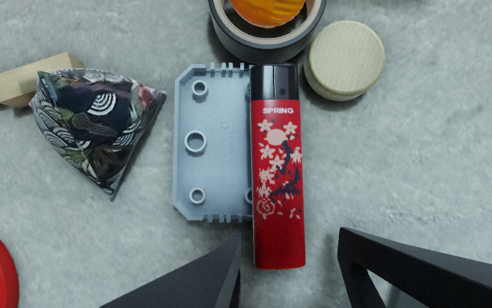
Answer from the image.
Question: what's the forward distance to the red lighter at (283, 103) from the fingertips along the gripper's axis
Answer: 1.1 cm

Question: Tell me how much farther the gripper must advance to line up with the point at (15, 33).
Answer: 4.1 cm

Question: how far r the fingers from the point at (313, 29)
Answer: 8.8 cm

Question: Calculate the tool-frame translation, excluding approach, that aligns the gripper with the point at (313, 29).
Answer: right: 1.0 cm; up: 8.5 cm

